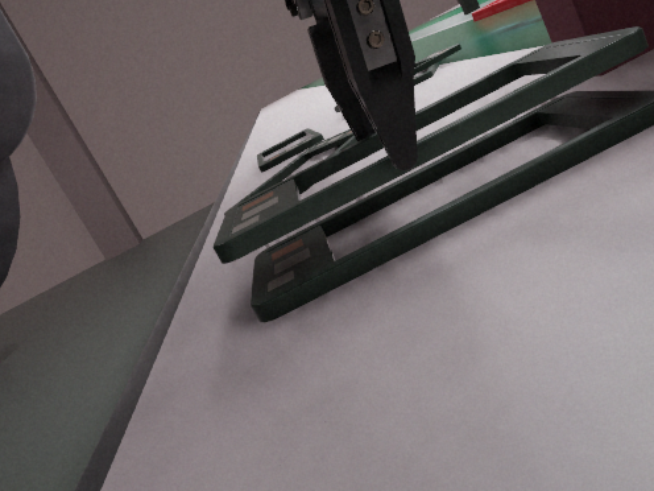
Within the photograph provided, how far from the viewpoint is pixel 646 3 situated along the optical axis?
305 mm

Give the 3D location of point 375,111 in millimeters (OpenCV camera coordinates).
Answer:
(15, -43, 195)

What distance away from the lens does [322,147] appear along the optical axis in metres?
0.54

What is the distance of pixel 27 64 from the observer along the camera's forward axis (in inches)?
9.82

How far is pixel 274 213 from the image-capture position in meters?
0.22

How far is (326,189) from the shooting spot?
207 millimetres

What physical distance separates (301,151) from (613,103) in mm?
439

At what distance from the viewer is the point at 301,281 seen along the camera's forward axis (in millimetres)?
214

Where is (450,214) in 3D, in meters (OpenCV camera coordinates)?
(0.042, -0.011, 0.211)

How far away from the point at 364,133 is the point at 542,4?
13.8 centimetres

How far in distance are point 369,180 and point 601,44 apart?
9.4cm

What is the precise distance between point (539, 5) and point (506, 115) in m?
0.17

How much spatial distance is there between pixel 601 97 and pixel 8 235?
10.19 inches

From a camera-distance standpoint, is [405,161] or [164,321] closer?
[405,161]

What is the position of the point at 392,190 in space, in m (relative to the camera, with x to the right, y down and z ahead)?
(0.030, -0.025, 0.279)

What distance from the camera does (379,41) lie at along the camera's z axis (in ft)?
0.60

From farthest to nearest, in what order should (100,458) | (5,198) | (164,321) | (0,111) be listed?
(164,321) > (5,198) > (0,111) > (100,458)

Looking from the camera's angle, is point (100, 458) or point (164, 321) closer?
point (100, 458)

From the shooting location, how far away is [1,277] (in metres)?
0.28

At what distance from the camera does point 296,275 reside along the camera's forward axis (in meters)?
0.23

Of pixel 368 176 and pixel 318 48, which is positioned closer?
pixel 368 176

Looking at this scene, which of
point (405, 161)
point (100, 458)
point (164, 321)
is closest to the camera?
point (100, 458)

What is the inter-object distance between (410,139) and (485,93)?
0.294 feet
